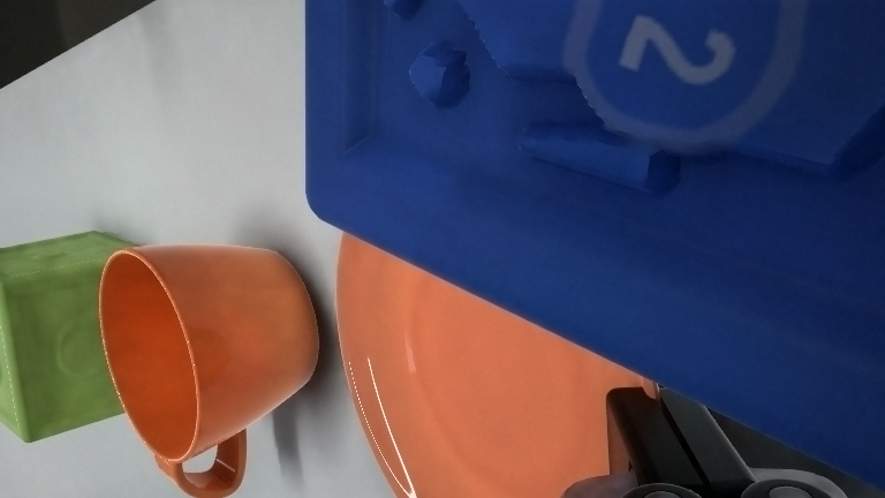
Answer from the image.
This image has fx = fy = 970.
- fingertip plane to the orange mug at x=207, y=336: 7 centimeters
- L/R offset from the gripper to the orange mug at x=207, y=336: 9 centimeters left
